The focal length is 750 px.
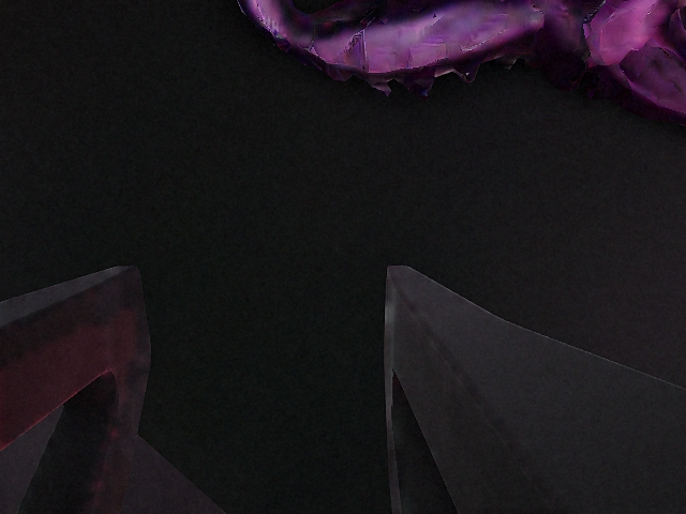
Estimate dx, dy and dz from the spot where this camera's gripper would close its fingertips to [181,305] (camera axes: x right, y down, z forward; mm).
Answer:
(-23, 3, 57)

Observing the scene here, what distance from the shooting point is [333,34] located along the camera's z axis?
14.0 centimetres

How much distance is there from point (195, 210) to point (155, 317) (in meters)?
0.023

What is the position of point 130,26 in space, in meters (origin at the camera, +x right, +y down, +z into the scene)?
(-0.043, -0.047, 0.152)

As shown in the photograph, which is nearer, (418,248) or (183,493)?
(418,248)

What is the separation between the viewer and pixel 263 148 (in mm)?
153

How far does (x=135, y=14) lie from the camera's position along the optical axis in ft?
0.498

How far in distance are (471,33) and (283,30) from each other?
1.47 inches

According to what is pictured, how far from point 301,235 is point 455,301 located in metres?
0.087

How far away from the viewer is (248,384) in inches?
6.10

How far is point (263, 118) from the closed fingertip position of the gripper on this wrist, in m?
0.066

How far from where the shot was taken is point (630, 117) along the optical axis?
0.506 feet

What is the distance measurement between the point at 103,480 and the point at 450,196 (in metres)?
0.095

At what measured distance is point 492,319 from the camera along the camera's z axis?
6.1 centimetres

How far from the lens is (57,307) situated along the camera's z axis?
0.068m

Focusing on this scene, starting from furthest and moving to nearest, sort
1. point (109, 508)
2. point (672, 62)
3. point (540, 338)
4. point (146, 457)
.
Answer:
point (146, 457), point (672, 62), point (109, 508), point (540, 338)

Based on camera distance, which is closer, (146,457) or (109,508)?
(109,508)

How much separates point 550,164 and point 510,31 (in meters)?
0.030

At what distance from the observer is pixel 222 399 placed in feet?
0.508

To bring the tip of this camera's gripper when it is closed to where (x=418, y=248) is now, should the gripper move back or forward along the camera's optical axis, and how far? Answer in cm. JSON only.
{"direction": "forward", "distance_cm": 5.7}

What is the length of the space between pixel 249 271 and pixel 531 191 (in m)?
0.060

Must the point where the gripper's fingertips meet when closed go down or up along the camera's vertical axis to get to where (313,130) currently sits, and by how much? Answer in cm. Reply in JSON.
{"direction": "up", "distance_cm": 3.3}

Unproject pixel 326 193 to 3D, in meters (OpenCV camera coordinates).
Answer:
(-0.003, -0.013, 0.154)

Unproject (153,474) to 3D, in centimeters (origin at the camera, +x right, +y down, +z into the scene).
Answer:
(-16.8, 19.3, 66.6)

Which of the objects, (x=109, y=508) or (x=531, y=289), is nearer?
(x=109, y=508)

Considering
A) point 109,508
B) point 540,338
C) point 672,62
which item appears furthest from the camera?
point 672,62

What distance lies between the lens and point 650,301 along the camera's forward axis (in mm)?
156
